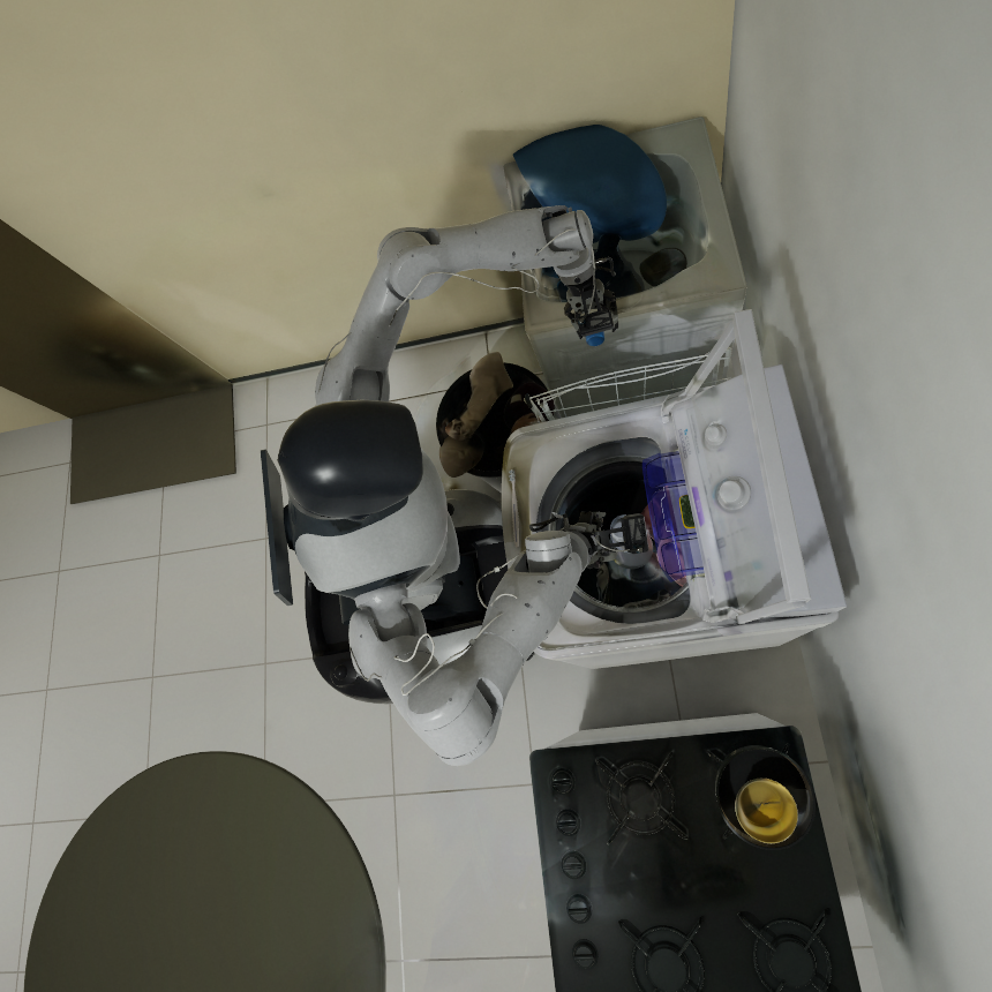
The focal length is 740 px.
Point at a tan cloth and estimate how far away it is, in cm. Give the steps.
Pixel: (490, 366)
Edges: (446, 432), (504, 363)
Span in pixels = √((504 - 446)² + (432 - 363)²) = 90 px
Physical span ≈ 27.8 cm
Distance from the camera = focal length · physical span / span in pixels = 740 · 27.8 / 90 = 228.6 cm
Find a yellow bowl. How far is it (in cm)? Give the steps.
Pixel: (776, 823)
Edges: (745, 831), (787, 790)
Span in pixels = √((787 - 745)² + (831 - 790)²) = 59 px
Physical span ≈ 10.9 cm
Distance from the camera = focal length · physical span / span in pixels = 740 · 10.9 / 59 = 136.7 cm
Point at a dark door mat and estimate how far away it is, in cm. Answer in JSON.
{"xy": [211, 442], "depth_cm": 302.9}
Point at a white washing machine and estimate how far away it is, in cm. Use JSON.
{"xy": [774, 516], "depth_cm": 116.7}
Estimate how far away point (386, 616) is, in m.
1.286
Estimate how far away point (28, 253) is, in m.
2.179
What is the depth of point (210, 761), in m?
2.091
